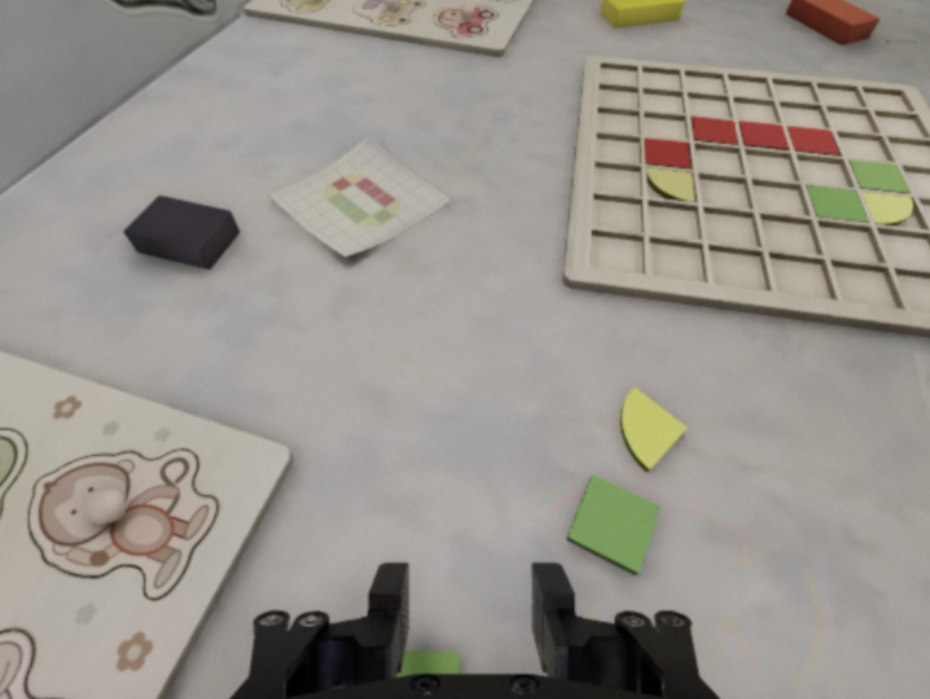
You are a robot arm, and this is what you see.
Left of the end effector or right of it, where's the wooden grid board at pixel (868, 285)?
right
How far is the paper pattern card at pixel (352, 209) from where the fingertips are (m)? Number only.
0.21
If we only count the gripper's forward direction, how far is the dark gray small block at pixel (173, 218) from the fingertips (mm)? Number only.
123
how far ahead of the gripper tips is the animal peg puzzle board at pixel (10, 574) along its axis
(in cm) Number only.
4
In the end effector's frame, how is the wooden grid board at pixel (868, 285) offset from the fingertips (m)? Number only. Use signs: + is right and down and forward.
0.20, -0.10, 0.11
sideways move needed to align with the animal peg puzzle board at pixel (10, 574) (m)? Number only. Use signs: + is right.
-0.15
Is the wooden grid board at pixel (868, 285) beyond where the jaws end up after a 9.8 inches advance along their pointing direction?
no
